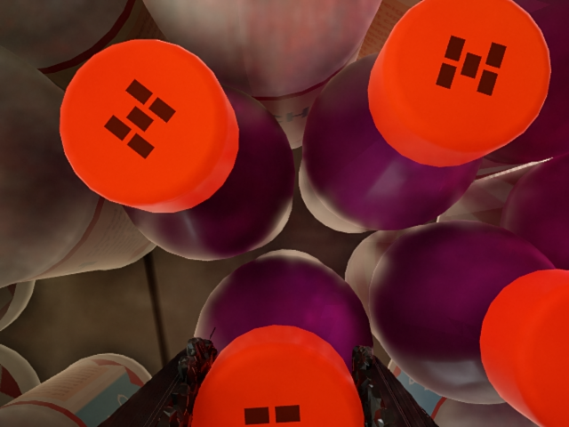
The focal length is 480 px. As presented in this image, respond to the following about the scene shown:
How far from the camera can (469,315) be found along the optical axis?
0.354ft

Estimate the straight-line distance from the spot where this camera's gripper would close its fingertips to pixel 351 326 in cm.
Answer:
3.0

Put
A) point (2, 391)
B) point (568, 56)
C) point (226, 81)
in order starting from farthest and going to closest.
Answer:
point (2, 391)
point (226, 81)
point (568, 56)

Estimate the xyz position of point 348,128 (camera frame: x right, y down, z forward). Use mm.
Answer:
(16, -21, 118)

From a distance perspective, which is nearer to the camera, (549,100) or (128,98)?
(128,98)

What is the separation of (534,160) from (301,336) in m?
0.112

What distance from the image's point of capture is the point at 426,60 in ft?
0.272

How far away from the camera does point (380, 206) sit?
0.129 metres

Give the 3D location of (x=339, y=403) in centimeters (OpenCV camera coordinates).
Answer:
(0.9, 3.1, 7.8)

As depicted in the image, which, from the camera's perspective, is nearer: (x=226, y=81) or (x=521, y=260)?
(x=521, y=260)

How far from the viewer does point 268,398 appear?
0.079 meters

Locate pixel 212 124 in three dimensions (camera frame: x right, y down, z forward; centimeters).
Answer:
(-1.2, -1.5, 8.1)

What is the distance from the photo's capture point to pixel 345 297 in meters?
0.131

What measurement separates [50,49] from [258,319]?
9.6cm

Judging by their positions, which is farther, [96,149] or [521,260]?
[521,260]

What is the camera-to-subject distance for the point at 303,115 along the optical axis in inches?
7.09

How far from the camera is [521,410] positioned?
87mm

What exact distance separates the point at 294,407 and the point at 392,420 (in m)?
0.017

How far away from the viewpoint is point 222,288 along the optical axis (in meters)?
0.135

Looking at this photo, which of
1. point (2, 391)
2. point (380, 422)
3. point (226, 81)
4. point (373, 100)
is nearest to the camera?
point (380, 422)

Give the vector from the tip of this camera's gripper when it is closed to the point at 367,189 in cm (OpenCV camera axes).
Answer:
(2.2, -3.8, 2.7)

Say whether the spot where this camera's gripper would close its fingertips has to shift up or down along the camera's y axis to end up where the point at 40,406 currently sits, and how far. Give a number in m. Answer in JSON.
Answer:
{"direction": "down", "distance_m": 0.034}

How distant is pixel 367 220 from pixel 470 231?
2.8 centimetres

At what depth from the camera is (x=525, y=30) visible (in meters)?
0.083

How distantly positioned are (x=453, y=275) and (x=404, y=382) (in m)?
0.105

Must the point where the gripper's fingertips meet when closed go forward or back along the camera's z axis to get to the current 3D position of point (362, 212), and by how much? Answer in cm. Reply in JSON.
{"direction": "forward", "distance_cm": 3.9}

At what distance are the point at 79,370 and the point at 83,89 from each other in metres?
0.164
